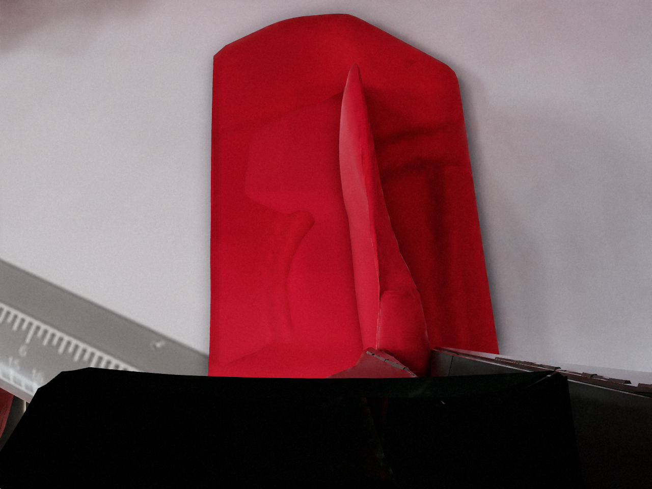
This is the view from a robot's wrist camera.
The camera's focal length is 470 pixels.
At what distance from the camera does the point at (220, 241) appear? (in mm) around 140 mm
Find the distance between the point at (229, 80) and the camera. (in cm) around 14.8 cm
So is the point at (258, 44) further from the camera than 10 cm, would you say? yes
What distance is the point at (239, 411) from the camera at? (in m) around 0.029 m
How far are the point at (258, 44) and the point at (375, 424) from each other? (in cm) around 11.9 cm
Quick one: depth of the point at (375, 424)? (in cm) around 9.3 cm
